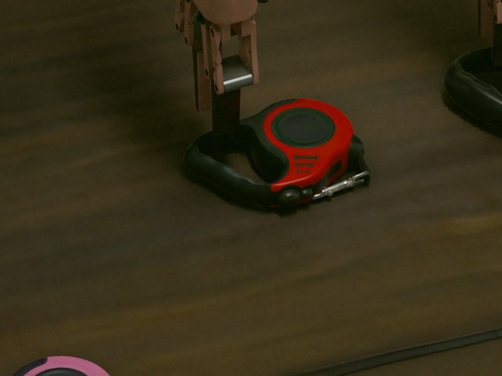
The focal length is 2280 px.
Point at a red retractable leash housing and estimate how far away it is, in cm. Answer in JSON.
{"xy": [292, 160], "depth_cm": 169.1}
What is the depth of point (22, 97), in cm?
179.1
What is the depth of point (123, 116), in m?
1.774
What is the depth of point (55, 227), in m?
1.678
